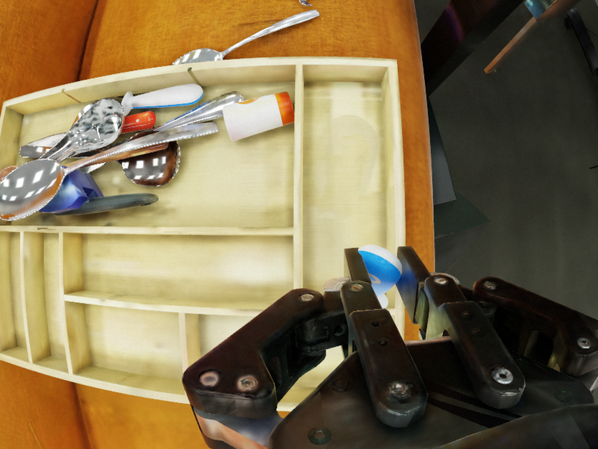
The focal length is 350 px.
Can you measure the spoon at column 103, row 129 to the spot at column 165, row 161? Round it.
Answer: roughly 8 cm
If I'm looking through this camera, how far away is the spot at column 16, row 133? Round it.
Answer: roughly 32 cm
The white cylindrical container at column 267, row 118 is how far from the red knife at column 146, row 118? Round it.
Answer: roughly 12 cm
Along the viewing direction, how far away is the spot at column 435, row 54? Round it.
Answer: roughly 60 cm
What depth does the camera see the white cylindrical container at column 267, row 118 at? Round it.
Answer: roughly 28 cm
